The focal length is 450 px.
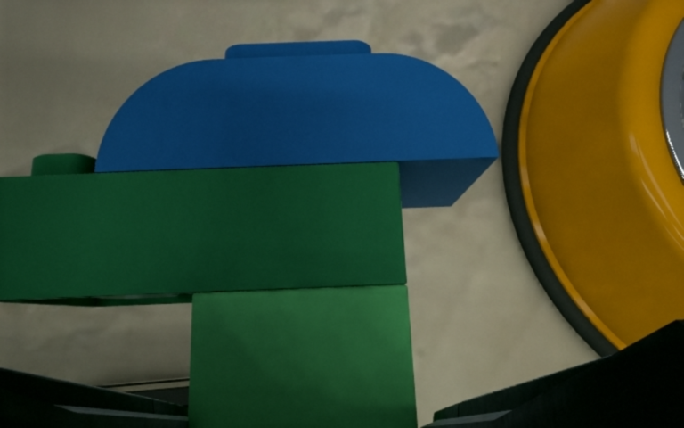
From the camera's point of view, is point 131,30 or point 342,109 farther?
point 131,30

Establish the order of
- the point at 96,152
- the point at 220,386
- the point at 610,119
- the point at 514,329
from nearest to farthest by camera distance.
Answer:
1. the point at 220,386
2. the point at 610,119
3. the point at 514,329
4. the point at 96,152

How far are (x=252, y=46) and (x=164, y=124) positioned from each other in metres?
0.021

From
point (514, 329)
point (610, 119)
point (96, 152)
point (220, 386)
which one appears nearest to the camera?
point (220, 386)

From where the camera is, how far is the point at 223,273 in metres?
0.066

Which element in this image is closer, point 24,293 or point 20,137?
point 24,293

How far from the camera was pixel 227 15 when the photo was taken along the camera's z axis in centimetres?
21.5

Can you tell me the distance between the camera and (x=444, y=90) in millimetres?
73

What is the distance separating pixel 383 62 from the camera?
7.4 centimetres

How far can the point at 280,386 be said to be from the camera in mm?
62

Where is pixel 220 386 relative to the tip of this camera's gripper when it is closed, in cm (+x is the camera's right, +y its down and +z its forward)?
(-1.2, -0.6, -0.9)

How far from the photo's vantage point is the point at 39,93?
0.679 feet

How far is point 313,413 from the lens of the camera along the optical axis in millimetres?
62

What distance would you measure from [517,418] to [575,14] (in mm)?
225

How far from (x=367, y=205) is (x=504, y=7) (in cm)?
18.9

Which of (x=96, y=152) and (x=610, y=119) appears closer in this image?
(x=610, y=119)

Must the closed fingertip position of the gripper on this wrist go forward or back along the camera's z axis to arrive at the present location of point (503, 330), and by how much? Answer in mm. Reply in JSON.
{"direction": "forward", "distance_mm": 107}

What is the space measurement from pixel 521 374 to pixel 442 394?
32mm

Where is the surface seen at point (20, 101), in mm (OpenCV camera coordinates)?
(-149, -52, 206)

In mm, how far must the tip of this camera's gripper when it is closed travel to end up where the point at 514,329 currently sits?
131

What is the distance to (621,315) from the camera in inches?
6.47

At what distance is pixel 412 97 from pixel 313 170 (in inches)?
0.80

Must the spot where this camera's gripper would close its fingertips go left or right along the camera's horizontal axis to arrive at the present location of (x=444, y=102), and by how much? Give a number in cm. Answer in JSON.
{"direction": "right", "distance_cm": 2.2}

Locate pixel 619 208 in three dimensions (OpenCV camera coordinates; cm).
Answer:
(9.5, -0.2, 15.3)

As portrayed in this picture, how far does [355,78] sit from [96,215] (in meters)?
0.046

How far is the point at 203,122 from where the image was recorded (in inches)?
2.82

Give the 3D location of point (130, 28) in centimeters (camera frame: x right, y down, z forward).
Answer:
(-10.2, -8.9, 21.4)
